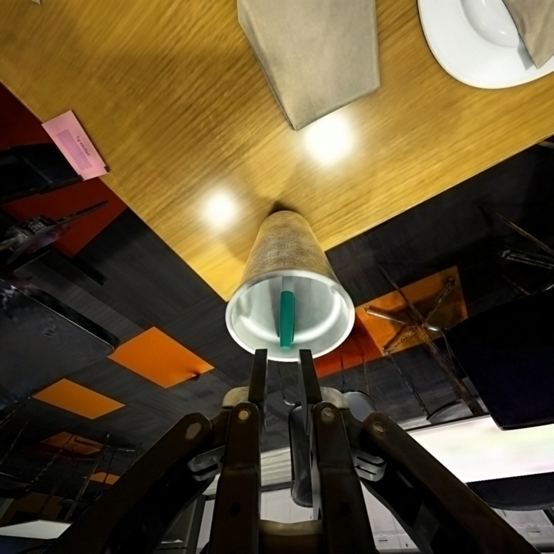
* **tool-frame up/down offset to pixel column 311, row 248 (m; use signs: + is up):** +0.06
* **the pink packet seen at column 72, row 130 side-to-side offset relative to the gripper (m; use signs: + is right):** -0.20
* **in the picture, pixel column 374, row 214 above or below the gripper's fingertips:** above
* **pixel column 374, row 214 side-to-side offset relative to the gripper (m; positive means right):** +0.11
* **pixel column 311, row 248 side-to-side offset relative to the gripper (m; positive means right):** +0.02
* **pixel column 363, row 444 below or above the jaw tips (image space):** below
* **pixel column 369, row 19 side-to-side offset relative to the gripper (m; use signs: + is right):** +0.07
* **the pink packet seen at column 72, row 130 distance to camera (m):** 0.21
